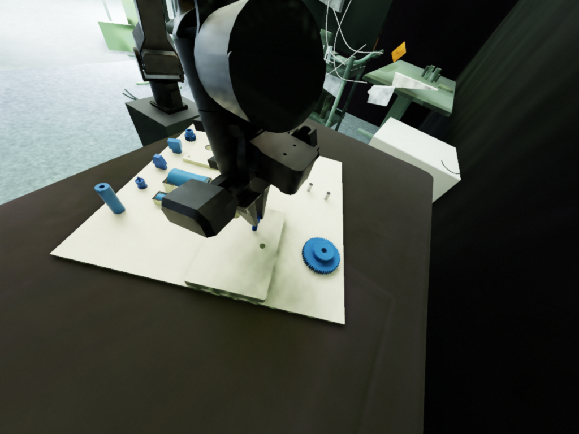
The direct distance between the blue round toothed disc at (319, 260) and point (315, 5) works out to 154 cm.
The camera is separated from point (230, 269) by 26 cm.
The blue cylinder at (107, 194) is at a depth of 26 cm.
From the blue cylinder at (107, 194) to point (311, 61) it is 30 cm.
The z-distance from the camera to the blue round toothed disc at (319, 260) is 30 cm.
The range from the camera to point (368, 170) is 52 cm.
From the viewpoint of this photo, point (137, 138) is 154 cm away.
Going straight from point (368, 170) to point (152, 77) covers 57 cm.
